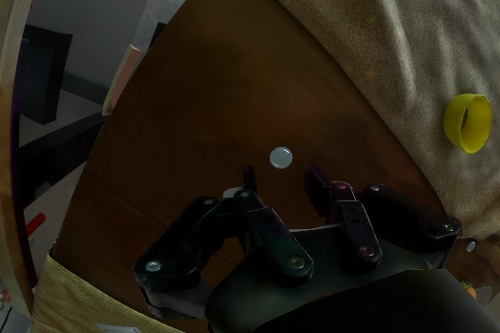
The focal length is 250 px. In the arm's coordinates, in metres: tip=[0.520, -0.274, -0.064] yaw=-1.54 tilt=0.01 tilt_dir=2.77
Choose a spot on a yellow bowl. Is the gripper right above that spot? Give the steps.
Yellow bowl: at (470, 131)
Going straight down, the gripper lands at: (273, 162)
Error right in the image ≈ 0.218 m
Error up in the image ≈ 0.022 m
Image right, in the arm's axes = (cos(yaw), sin(yaw)) = (cos(-1.54), sin(-1.54)) = (0.031, -1.000)
Image up, in the arm's axes = (-sin(yaw), cos(yaw)) = (1.000, 0.031)
Move = error right × image right + error up × image up = 0.218 × (0.031, -1.000) + 0.022 × (1.000, 0.031) = (0.029, -0.217) m
New position = tip + move = (0.520, -0.274) + (0.029, -0.217) = (0.549, -0.491) m
Distance to move = √(0.029² + (-0.217)²) = 0.219 m
Lined up (within 0.02 m)? 0.219 ≥ 0.02, so no
